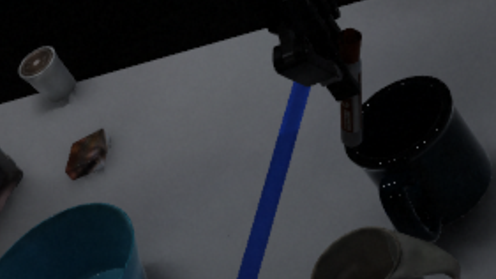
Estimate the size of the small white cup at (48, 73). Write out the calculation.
Physical span ~ 6.3 cm
Edge pixels: (29, 54), (69, 95)
Span in the image = sqrt((69 - 29)**2 + (95 - 54)**2) = 57 px
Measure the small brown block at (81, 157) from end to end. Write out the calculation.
Physical span ~ 4.8 cm
Edge pixels: (65, 166), (107, 145)
Span in the image = sqrt((107 - 65)**2 + (166 - 145)**2) = 47 px
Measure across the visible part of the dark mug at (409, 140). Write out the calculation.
Physical span ~ 13.3 cm
Edge pixels: (377, 90), (459, 217)
Span in the image = sqrt((459 - 377)**2 + (217 - 90)**2) = 151 px
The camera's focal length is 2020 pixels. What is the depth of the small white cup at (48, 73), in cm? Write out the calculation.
Depth = focal length * physical span / span in the image = 2020 * 6.3 / 57 = 223.3 cm
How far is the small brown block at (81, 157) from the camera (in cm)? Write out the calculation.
Depth = focal length * physical span / span in the image = 2020 * 4.8 / 47 = 206.3 cm
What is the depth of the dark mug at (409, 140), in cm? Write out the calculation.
Depth = focal length * physical span / span in the image = 2020 * 13.3 / 151 = 177.9 cm
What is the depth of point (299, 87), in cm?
200.9
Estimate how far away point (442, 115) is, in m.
1.712
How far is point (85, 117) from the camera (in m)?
2.158
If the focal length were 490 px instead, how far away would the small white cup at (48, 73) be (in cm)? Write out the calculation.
Depth = focal length * physical span / span in the image = 490 * 6.3 / 57 = 54.2 cm
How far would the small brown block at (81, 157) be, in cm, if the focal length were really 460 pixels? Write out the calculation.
Depth = focal length * physical span / span in the image = 460 * 4.8 / 47 = 47.0 cm
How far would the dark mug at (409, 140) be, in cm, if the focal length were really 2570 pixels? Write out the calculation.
Depth = focal length * physical span / span in the image = 2570 * 13.3 / 151 = 226.4 cm
